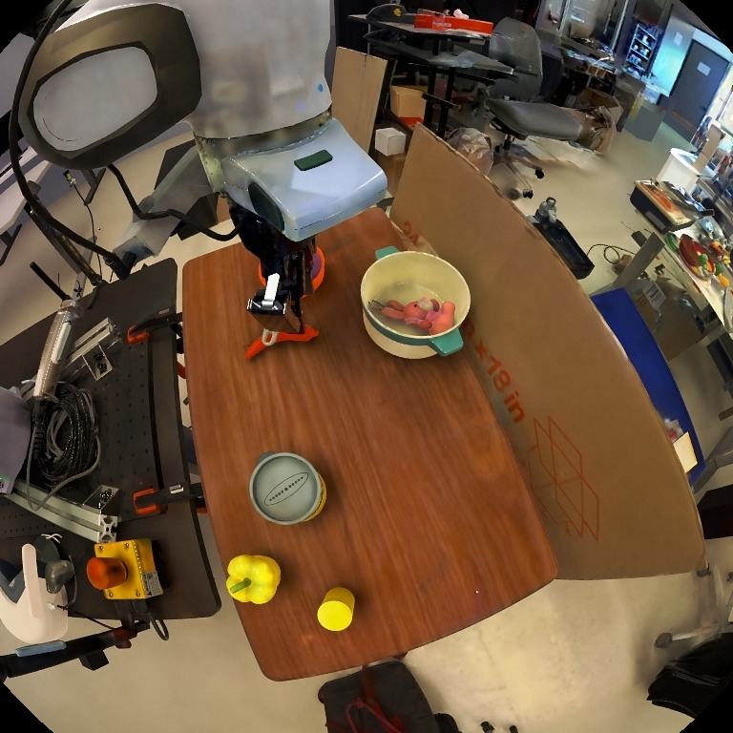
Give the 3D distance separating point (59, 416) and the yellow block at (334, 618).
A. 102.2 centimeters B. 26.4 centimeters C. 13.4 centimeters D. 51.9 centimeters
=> D.
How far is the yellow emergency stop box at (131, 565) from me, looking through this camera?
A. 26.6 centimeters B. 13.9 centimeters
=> A.
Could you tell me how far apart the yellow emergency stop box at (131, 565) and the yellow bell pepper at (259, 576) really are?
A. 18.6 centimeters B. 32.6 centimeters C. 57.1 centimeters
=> A.
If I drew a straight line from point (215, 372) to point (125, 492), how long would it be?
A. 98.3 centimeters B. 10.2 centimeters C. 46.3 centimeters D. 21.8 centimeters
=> D.
